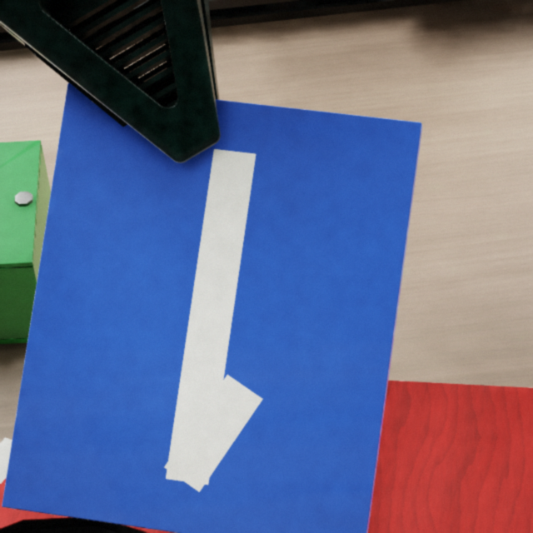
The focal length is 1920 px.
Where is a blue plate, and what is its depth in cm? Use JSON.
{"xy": [255, 249], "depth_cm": 54.5}
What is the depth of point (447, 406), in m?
0.595
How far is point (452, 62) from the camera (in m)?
0.864
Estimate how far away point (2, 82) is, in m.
0.870
